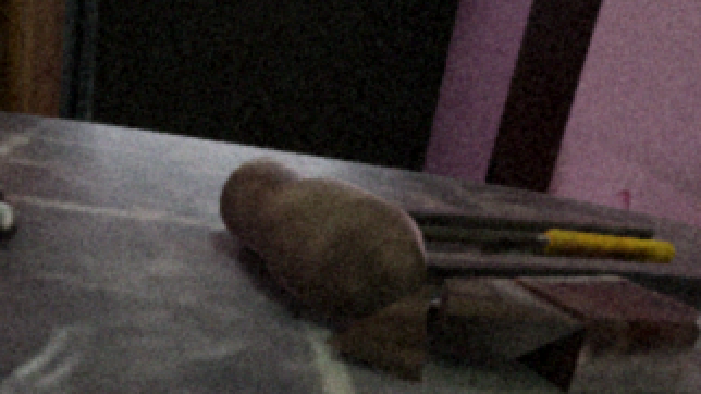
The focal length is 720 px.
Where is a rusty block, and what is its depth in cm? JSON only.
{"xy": [601, 358], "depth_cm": 18.9}
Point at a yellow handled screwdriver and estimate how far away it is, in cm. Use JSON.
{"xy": [593, 242], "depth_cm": 31.3}
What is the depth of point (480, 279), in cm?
20.2
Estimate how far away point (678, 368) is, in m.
0.200
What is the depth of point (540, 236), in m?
0.305
